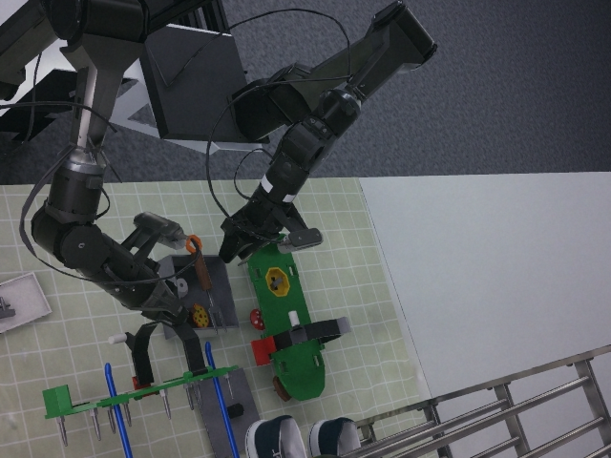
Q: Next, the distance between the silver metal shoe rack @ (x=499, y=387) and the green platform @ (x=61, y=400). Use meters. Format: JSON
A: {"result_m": 0.66}
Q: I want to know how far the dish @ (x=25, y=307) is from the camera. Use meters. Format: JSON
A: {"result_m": 1.32}
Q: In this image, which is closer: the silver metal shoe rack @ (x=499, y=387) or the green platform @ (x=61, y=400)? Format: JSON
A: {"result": "green platform"}
